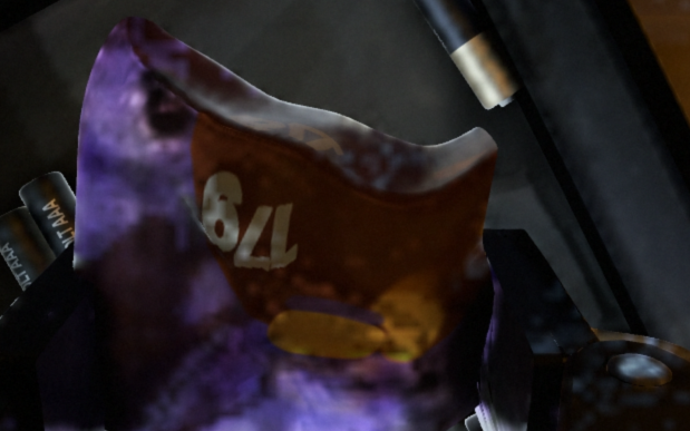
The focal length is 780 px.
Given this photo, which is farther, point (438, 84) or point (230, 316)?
point (438, 84)

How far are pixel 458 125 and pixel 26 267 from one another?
101 millimetres

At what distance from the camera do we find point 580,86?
0.494ft

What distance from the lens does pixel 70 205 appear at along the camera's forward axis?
0.17 meters

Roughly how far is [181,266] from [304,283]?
0.01 metres

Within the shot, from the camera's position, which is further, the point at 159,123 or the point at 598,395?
the point at 159,123

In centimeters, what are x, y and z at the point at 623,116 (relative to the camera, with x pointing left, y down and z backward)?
(-5.0, -1.8, -14.0)

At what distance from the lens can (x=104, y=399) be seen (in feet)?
0.30

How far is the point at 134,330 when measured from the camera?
87 mm

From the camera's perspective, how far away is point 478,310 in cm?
8.9

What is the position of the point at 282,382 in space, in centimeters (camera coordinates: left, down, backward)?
(0.7, 1.9, -8.7)

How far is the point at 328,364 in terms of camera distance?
0.09 metres

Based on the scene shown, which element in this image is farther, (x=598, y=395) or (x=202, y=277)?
(x=202, y=277)

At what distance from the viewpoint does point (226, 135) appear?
81mm

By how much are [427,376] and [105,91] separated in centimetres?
5.0

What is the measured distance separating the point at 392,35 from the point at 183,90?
9.9cm

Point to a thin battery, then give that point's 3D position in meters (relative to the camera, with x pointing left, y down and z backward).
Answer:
(454, 22), at (-0.024, -0.042, -0.167)

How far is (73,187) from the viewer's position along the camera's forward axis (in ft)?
0.59
